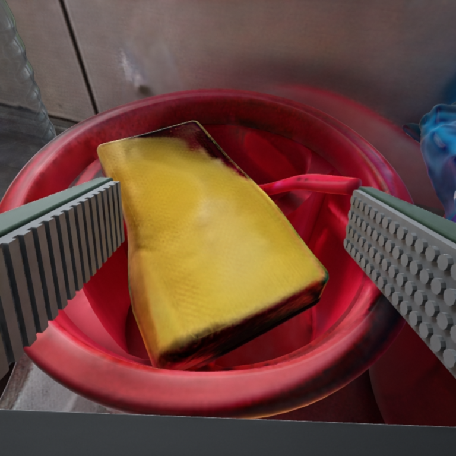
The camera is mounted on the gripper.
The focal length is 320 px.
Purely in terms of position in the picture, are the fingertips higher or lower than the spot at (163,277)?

higher

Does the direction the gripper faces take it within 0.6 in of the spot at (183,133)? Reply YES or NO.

NO

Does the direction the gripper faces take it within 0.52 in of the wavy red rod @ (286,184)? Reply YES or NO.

NO

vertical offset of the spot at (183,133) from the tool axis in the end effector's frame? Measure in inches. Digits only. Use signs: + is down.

-1.0

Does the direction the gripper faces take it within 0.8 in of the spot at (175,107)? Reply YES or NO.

NO

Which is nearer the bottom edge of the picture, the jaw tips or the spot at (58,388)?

the spot at (58,388)

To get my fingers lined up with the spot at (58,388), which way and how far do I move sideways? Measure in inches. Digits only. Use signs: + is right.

-4.1

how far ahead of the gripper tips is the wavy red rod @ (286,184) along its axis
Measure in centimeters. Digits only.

2.9

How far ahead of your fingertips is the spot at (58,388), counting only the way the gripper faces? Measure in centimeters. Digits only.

2.8

